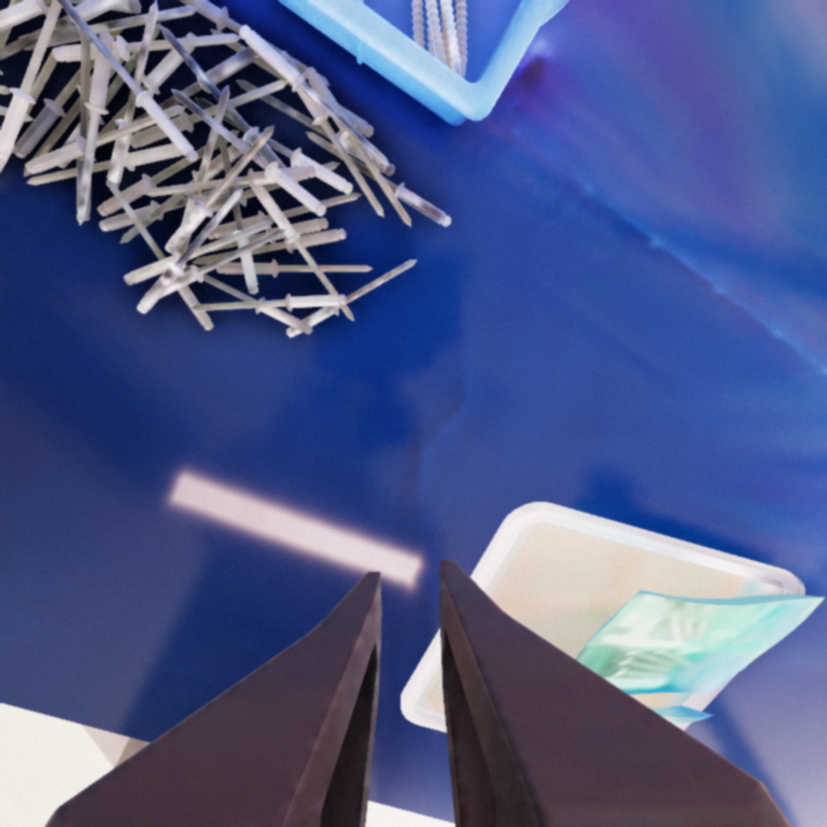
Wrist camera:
Question: Would the surface at (489, 144) remain out ahead of the end effector after it moves 4.2 cm forward? Return a boolean.
Answer: true

Question: Would the surface at (64, 502) remain out ahead of the end effector after it moves 10 cm forward? Return a boolean.
Answer: false

Question: Would the surface at (425, 198) remain out ahead of the end effector after it moves 15 cm forward? Return a boolean.
Answer: false

Question: Could you tell me how far to the left or right the surface at (489, 144) is from the fingers in centimeters?
Answer: right by 2.2

